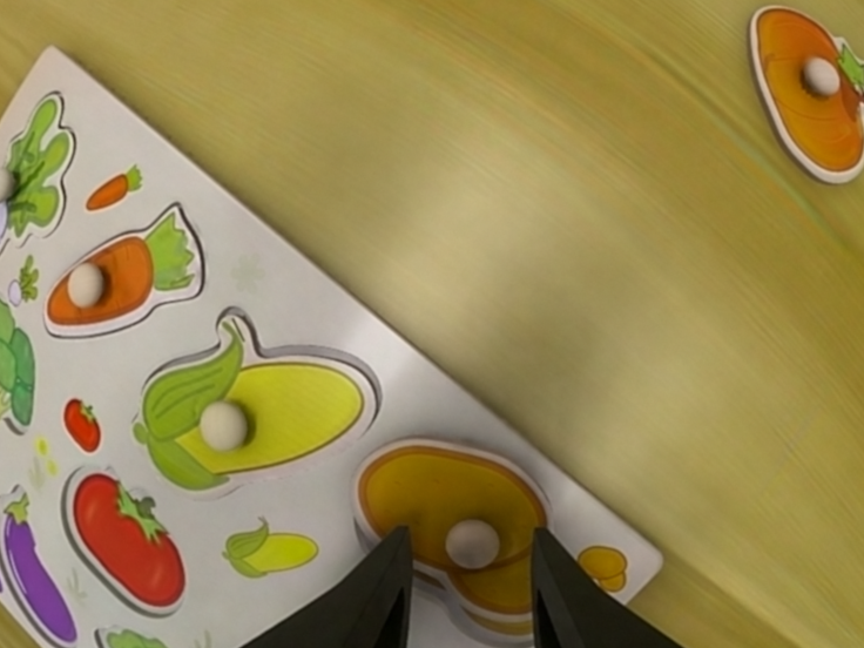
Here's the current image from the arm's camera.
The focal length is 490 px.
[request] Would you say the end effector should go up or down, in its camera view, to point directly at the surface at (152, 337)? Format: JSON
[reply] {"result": "up"}
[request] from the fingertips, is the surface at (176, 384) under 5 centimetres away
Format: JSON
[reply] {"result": false}
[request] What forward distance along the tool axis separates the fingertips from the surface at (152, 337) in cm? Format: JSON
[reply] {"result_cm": 3.1}
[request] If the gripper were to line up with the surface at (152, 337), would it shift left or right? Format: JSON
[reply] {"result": "left"}
